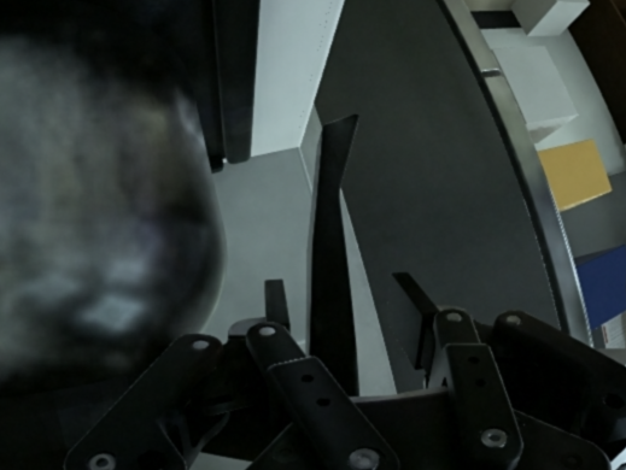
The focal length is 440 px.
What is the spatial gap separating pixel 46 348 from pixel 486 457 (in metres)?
0.10

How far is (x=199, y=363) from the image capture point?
10.3 cm

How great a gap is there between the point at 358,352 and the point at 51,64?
302 millimetres

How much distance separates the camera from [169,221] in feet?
0.39

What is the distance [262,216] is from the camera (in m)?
0.34

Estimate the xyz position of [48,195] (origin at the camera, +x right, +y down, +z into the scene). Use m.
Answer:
(-0.063, -0.009, 0.091)

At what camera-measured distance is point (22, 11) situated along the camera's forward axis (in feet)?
0.32

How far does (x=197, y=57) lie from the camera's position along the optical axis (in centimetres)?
17.4

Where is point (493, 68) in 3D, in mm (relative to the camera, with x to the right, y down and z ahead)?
(258, -230, 548)

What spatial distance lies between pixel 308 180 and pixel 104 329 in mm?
263

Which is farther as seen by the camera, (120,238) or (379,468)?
(120,238)

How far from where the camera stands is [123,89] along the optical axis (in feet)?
0.38

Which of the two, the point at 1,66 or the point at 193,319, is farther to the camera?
the point at 193,319

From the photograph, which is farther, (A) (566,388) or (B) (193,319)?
(B) (193,319)

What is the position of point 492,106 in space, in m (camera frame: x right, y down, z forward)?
(0.245, -0.170, 0.540)

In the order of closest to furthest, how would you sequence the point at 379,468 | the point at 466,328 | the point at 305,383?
the point at 379,468, the point at 305,383, the point at 466,328

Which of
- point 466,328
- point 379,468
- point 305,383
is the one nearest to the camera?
point 379,468

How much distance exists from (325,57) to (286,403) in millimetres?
195

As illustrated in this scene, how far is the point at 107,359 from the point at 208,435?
1.37 inches

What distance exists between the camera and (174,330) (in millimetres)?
127

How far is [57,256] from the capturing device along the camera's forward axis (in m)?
0.09

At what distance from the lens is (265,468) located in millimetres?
74

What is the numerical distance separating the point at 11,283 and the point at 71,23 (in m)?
0.08
